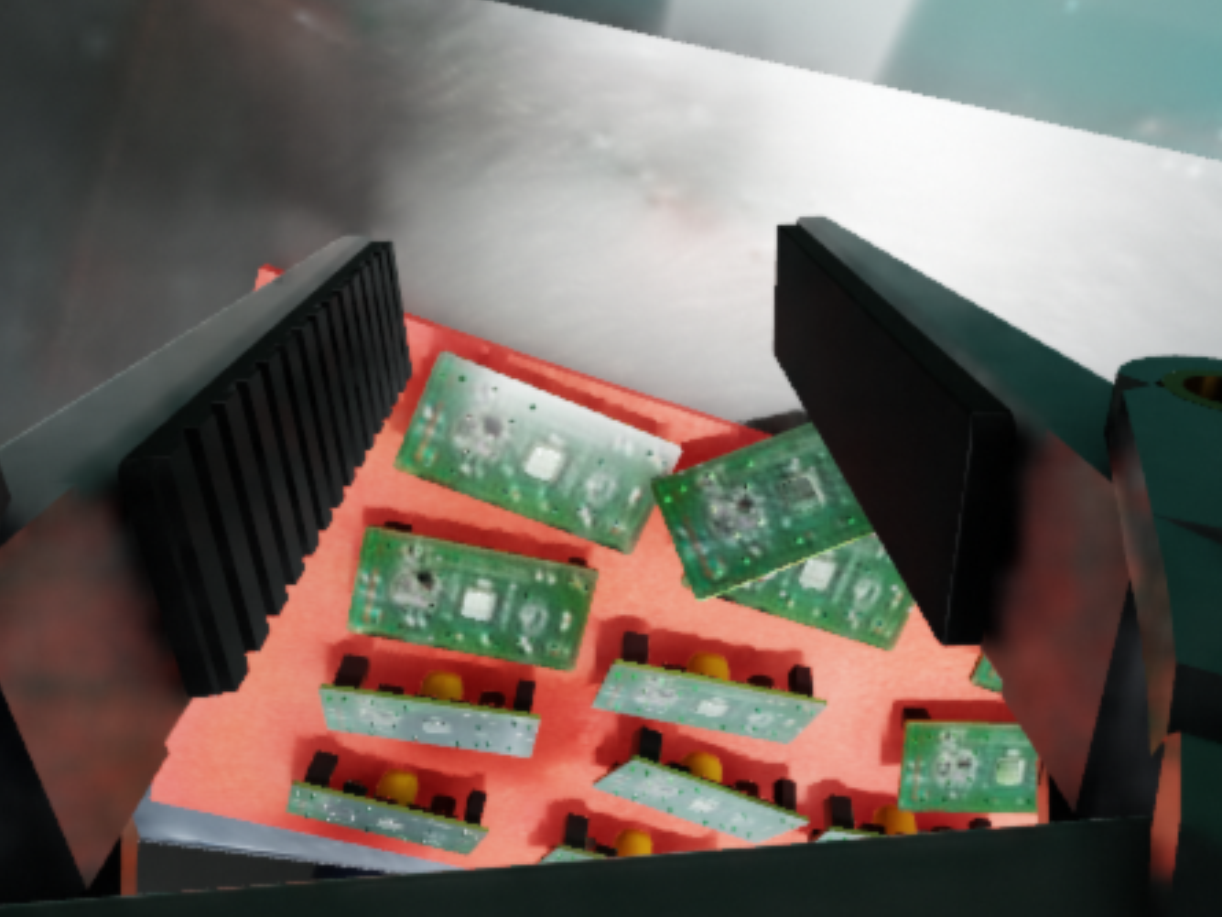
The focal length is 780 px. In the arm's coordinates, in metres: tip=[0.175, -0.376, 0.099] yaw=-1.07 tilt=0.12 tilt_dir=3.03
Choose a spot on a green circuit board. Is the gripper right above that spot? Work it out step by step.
Green circuit board: at (514, 610)
Spot straight below the gripper: (607, 197)
Error right in the image ~ -0.026 m
Error up in the image ~ -0.097 m
Image right, in the arm's axes = (cos(yaw), sin(yaw)) = (cos(-1.07), sin(-1.07)) = (0.480, -0.877)
Image up, in the arm's axes = (-sin(yaw), cos(yaw)) = (0.877, 0.480)
Move = error right * image right + error up * image up = -0.026 * (0.480, -0.877) + (-0.097) * (0.877, 0.480) = (-0.098, -0.024) m
Goal = tip + move = (0.175, -0.376) + (-0.098, -0.024) = (0.077, -0.400) m
Length of the move = sqrt((-0.098)**2 + (-0.024)**2) = 0.101 m
Lined up (within 0.02 m)? 0.101 >= 0.02, so no
